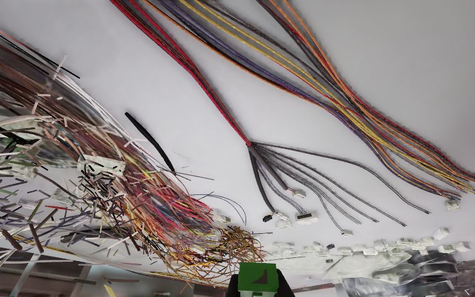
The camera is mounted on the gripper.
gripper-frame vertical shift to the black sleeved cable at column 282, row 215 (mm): down by 158
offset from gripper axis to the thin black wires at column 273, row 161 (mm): right by 33, down by 30
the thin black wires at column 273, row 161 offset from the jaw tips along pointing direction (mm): 161
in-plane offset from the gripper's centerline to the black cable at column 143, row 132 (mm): left by 102, up by 12
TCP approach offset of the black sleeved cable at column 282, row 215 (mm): 210
